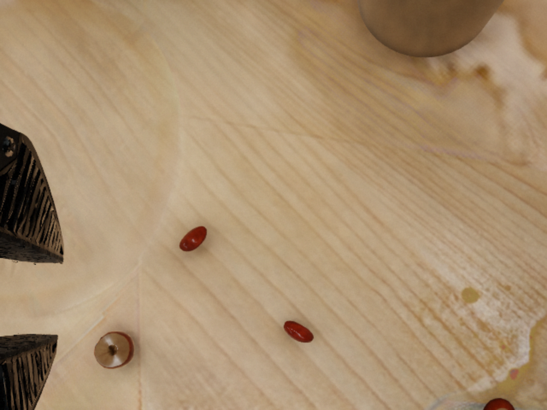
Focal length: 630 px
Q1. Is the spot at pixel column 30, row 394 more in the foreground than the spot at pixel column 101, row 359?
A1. Yes

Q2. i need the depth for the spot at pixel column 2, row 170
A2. About 5.7 inches

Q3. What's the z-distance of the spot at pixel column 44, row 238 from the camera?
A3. About 6.8 inches

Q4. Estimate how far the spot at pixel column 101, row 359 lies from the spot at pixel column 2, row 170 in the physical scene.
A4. About 4.3 inches

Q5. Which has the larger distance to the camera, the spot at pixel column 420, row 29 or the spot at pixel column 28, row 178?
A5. The spot at pixel column 420, row 29

